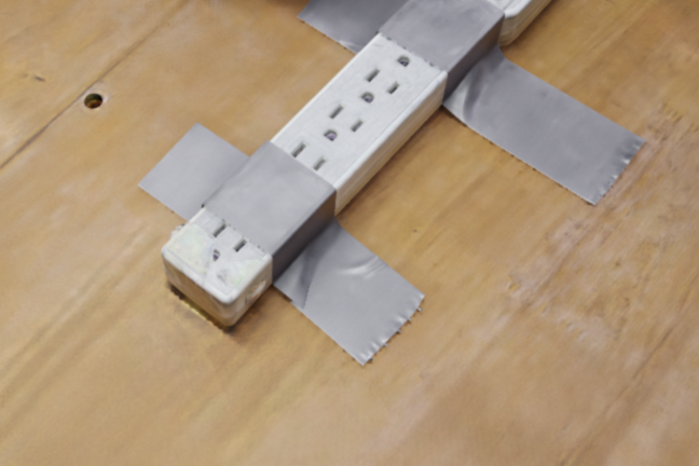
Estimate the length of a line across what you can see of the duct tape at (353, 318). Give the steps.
Real size ≈ 14.9 cm
Edge pixels: (179, 140), (405, 321)
Apparent size = √((405 - 179)² + (321 - 140)²) = 290 px
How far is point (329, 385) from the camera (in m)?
0.519
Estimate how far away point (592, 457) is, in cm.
49.9
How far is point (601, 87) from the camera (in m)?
0.582
